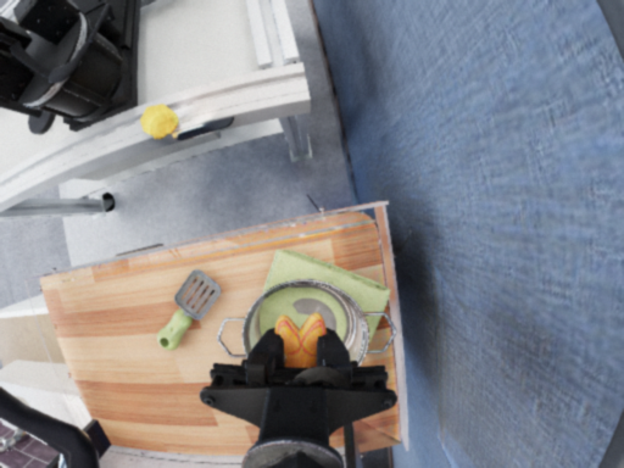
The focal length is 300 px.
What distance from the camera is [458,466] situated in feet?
0.833

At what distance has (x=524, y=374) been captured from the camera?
0.479ft

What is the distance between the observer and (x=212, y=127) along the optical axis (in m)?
0.257

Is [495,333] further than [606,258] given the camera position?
Yes

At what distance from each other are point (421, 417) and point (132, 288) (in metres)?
0.476

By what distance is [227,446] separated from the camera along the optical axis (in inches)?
10.96

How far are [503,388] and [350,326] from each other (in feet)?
0.463

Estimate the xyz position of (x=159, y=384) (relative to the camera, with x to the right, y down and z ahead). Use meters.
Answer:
(-0.167, 0.165, 0.272)

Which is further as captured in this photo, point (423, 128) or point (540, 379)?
point (423, 128)

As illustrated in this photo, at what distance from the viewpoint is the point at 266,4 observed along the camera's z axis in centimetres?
25.2

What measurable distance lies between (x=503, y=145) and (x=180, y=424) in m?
0.399

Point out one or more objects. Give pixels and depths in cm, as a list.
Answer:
- silver metal pot [355,338]: 25.2 cm
- spatula [179,319]: 24.7 cm

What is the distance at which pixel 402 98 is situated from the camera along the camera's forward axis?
0.943 feet

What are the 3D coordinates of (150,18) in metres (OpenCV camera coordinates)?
(-0.208, -0.276, 0.278)

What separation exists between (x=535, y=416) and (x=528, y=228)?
0.396 feet

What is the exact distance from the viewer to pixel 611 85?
0.060m

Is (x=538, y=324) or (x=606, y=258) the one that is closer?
(x=606, y=258)

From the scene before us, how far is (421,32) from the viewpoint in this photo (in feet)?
0.651
